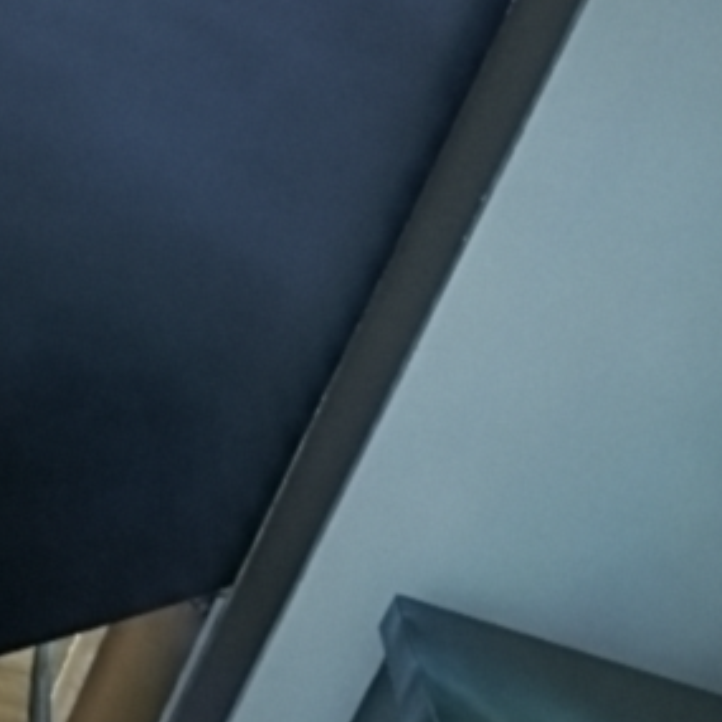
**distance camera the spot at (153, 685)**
It's roughly 64.7 cm from the lens.

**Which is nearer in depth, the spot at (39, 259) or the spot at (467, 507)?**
The spot at (39, 259), I think.

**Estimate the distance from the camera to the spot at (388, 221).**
It's 51.8 cm away.

